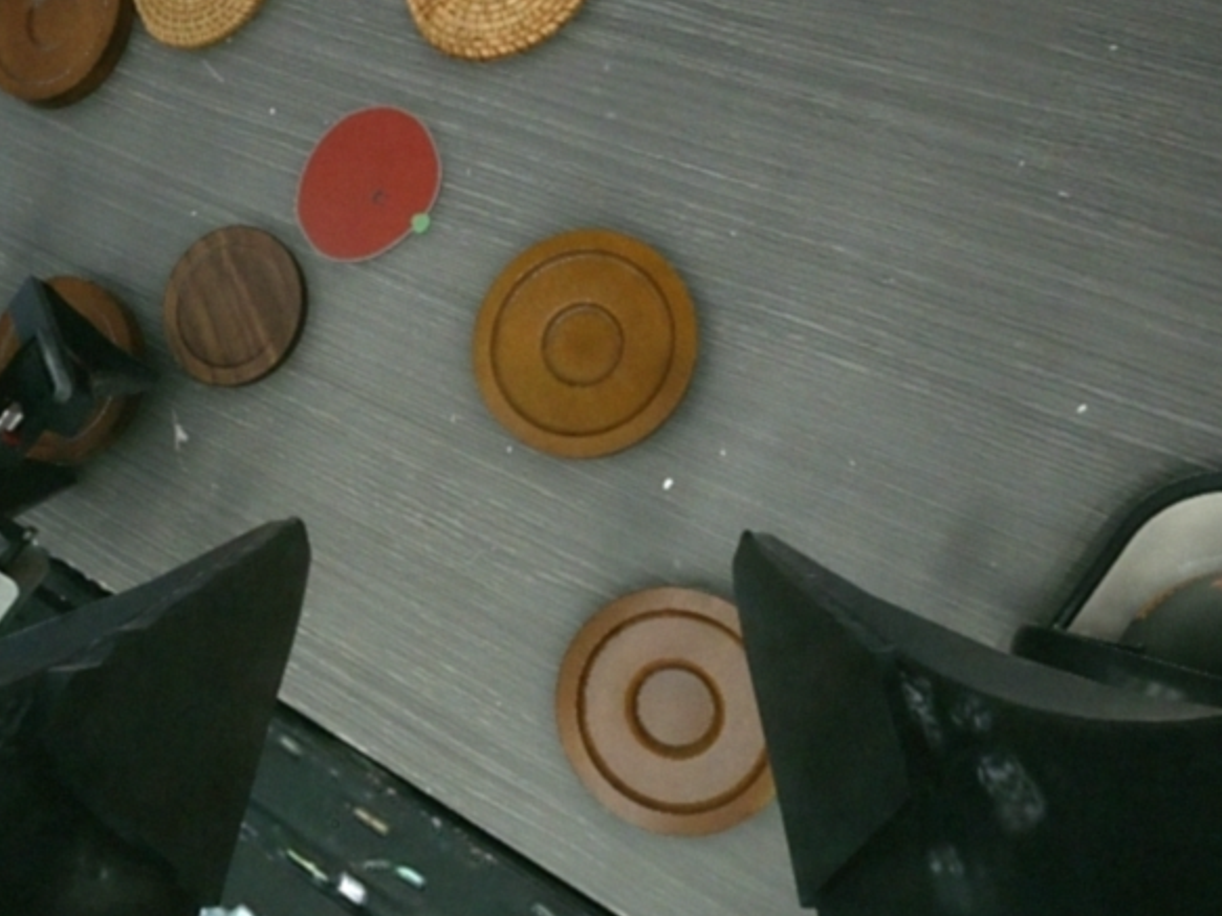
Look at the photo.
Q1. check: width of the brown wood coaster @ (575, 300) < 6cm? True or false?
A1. False

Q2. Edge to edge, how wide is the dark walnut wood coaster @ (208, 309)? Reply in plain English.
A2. Measured across, the dark walnut wood coaster @ (208, 309) comes to 9cm.

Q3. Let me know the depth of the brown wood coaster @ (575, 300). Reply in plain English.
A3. The image puts the brown wood coaster @ (575, 300) at a depth of 37cm.

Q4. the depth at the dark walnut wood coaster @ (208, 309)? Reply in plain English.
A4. Relative to the camera, the dark walnut wood coaster @ (208, 309) sits at a depth of 43cm.

